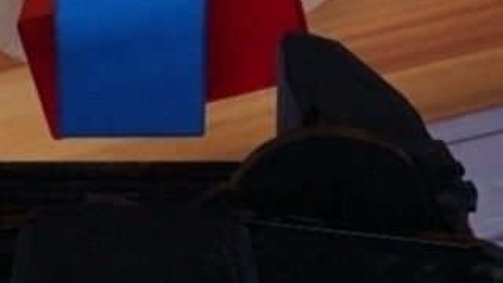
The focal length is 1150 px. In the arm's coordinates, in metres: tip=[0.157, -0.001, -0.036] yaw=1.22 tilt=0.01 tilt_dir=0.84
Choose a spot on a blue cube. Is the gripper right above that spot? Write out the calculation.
Blue cube: pixel (139, 66)
Going straight down, the gripper lands at: (131, 74)
Gap right in the image ≈ 0.002 m
Gap up in the image ≈ 0.002 m
Image right, in the arm's axes = (cos(yaw), sin(yaw)) = (cos(1.22), sin(1.22)) = (0.344, 0.939)
Image up, in the arm's axes = (-sin(yaw), cos(yaw)) = (-0.939, 0.344)
Move = gap right × image right + gap up × image up = 0.002 × (0.344, 0.939) + 0.002 × (-0.939, 0.344) = (-0.001, 0.003) m
Target = tip + move = (0.157, -0.001) + (-0.001, 0.003) = (0.156, 0.002) m
Distance to move = √((-0.001)² + 0.003²) = 0.003 m
Lined up (within 0.02 m)? 0.003 < 0.02, so yes
